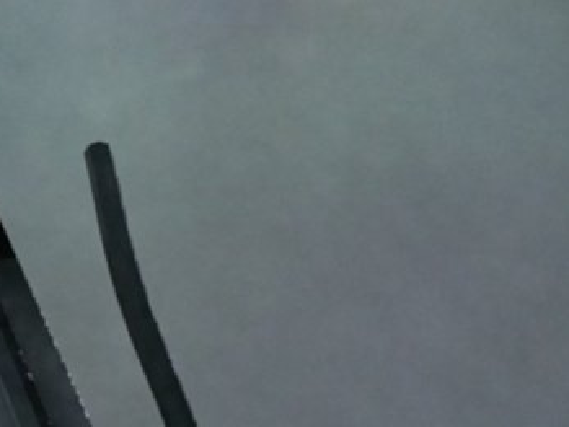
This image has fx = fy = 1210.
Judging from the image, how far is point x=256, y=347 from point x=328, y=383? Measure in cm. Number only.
9

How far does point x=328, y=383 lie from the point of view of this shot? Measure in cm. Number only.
138

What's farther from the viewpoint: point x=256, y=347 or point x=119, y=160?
point x=119, y=160

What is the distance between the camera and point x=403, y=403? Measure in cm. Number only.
137

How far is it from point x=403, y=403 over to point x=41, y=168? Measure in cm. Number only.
58

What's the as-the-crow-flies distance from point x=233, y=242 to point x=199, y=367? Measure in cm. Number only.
22

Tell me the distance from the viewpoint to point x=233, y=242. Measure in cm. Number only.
154

